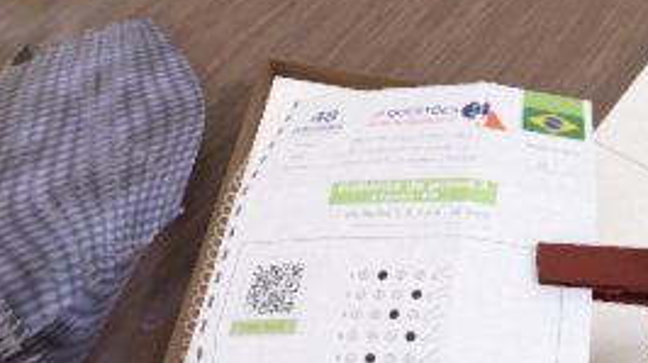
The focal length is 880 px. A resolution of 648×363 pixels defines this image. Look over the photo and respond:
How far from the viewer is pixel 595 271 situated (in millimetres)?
419

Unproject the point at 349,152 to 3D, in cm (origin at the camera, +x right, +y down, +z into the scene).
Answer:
(1.5, -1.6, 51.0)

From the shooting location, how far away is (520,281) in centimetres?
42.5

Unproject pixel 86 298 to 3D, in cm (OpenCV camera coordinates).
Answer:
(-12.7, 6.4, 50.2)

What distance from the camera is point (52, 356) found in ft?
1.655

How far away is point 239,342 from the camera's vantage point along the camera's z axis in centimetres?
45.5

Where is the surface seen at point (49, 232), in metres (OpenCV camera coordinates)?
(-0.143, 0.028, 0.498)

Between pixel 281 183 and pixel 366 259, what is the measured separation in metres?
0.082

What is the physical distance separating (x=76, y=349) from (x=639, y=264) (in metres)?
0.320

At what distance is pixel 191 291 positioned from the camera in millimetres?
523

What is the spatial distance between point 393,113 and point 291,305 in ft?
0.467

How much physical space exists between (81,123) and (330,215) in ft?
0.601

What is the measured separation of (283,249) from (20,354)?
0.142 metres

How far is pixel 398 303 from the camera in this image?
0.429 meters

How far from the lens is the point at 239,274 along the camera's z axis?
479mm

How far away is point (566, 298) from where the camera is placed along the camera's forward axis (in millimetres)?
419

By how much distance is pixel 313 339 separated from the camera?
1.431 feet
